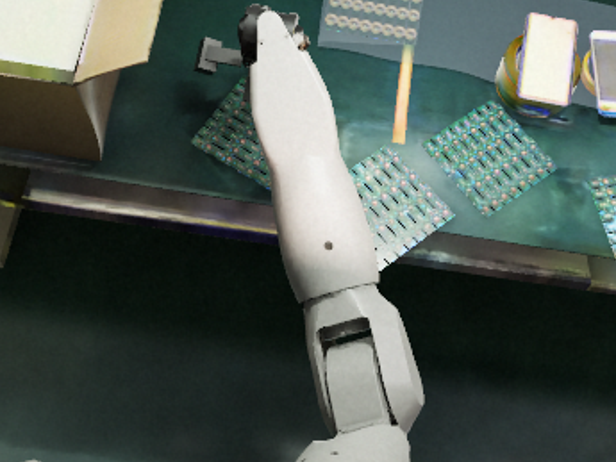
Which sits further from the lens, pixel [397, 359] or the green circuit board panel at [381, 222]?
The green circuit board panel at [381, 222].
Pixel [136, 168] is how far from the camera?
1.37 m.
Tell me which of the translucent plastic strip at [407, 15] and pixel [318, 150] sits nearer to the lens.
Pixel [318, 150].
Along the viewing direction, how far away is pixel [277, 172]?
1.16 m.
Along the viewing direction, how far away is pixel [100, 330]?
2.08 m.
What's the camera depth reading for pixel [109, 247]?
2.16 m.
